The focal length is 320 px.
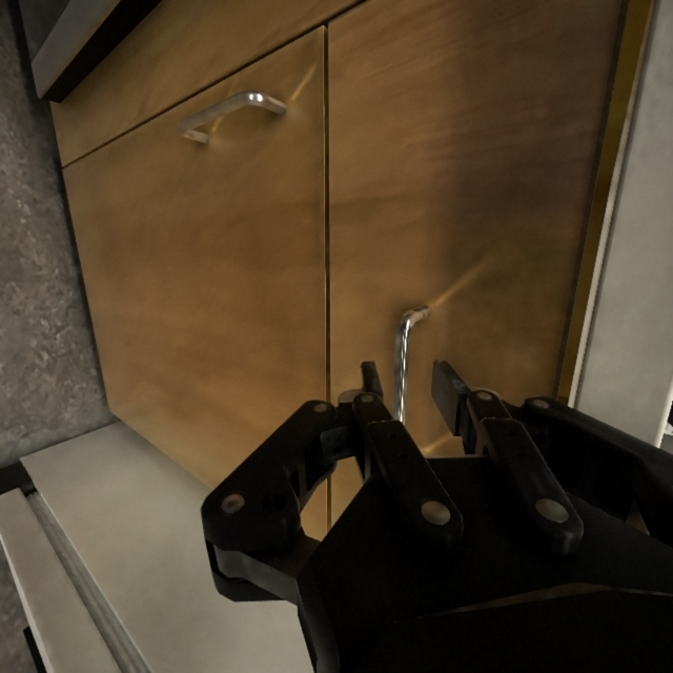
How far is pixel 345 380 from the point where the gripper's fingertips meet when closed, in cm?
8.4

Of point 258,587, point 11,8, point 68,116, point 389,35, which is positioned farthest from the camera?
point 11,8

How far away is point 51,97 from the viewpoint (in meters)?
0.478

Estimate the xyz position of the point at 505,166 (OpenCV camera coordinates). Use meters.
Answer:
(0.083, -0.084, 0.159)

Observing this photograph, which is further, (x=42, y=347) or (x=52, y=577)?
(x=42, y=347)

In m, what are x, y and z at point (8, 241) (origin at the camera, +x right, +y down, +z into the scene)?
(-0.596, -0.173, 0.586)

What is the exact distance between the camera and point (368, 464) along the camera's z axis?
10.4 centimetres

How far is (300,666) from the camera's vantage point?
31.0cm

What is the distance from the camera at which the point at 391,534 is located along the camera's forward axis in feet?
0.239

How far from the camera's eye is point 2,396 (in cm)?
61.0

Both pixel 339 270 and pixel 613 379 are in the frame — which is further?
pixel 339 270

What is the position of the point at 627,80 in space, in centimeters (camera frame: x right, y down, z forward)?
(21.4, -18.8, 23.6)

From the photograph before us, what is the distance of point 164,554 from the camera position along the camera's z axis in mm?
425

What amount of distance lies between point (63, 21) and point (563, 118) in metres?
0.546

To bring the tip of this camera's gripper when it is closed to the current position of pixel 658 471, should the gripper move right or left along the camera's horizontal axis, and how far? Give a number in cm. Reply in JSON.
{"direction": "right", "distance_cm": 4.9}

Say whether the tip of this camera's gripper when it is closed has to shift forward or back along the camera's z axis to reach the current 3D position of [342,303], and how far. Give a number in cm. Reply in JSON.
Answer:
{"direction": "forward", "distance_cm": 6.6}

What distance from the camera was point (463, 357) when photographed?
190 mm

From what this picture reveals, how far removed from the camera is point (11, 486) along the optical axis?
555mm

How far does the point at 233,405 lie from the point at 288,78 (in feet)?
0.992

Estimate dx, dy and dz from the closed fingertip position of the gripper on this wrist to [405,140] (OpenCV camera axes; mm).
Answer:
(5, -135, 15)

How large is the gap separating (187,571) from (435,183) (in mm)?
501

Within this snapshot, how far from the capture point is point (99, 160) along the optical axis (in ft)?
1.471

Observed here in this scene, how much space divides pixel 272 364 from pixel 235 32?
0.270m

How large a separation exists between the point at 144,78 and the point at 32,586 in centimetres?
59.7

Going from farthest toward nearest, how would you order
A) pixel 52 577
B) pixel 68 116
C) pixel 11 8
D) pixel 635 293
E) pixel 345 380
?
pixel 11 8 > pixel 68 116 > pixel 52 577 > pixel 345 380 > pixel 635 293

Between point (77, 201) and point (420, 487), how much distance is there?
691 mm
